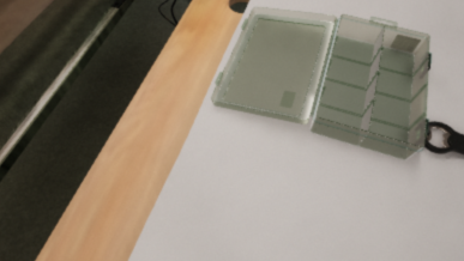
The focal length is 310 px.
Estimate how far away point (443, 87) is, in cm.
45.6
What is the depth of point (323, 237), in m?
0.349
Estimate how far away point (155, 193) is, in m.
0.392
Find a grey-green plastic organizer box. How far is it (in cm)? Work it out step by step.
Position in the image: (369, 90)
Opposite edges: (236, 44), (427, 99)
Size in pixels = sqrt((427 - 236)^2 + (99 - 44)^2) = 199 px
Physical size: about 27.8 cm
Distance = focal length * physical size / size in pixels = 310 * 27.8 / 199 = 43.3 cm
